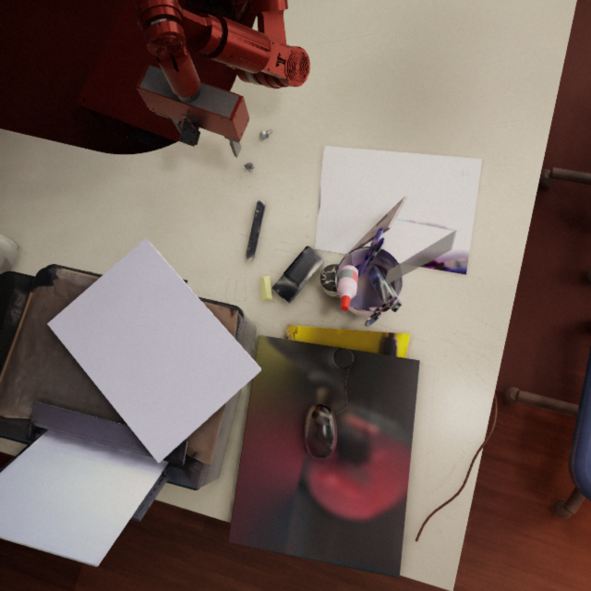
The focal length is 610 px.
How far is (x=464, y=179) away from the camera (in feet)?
3.888

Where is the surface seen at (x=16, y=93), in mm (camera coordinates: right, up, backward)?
(-984, 711, -2162)

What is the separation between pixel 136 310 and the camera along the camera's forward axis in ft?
3.313

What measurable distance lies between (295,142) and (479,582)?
133.0 centimetres

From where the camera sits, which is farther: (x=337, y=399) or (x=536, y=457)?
(x=536, y=457)

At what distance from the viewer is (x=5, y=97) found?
2.163 meters

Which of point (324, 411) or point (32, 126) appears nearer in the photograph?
point (324, 411)

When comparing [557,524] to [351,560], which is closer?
[351,560]

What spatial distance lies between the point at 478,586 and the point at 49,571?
126.2 cm

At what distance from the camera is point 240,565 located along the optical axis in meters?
1.800

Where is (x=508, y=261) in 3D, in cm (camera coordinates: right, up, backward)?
(39.9, 6.3, -115.0)

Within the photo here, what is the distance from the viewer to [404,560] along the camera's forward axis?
1070mm

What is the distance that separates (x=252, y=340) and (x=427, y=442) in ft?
1.205

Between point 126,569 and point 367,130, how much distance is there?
1447 mm

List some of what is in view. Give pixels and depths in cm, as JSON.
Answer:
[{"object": "printer", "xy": [105, 428], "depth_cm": 98.6}, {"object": "dark rectangular slab", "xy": [373, 458], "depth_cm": 108.4}]

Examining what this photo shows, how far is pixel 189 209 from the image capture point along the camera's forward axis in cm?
122.7

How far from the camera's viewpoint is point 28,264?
1.236m

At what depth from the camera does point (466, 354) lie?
1126 millimetres
